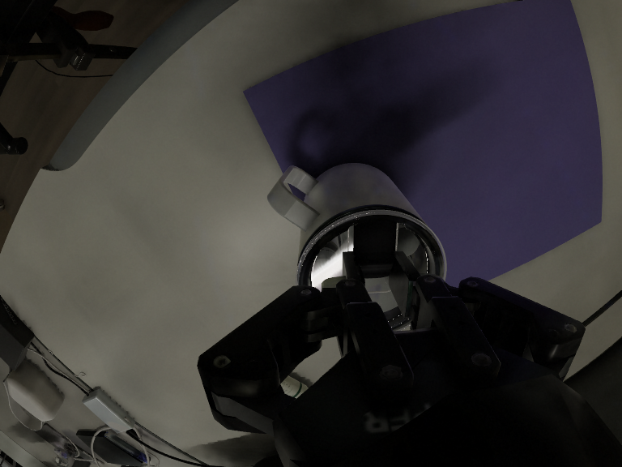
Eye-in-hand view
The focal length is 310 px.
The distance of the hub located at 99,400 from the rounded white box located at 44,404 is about 16.9cm.
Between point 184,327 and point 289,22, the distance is 32.9cm.
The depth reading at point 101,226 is 27.4cm.
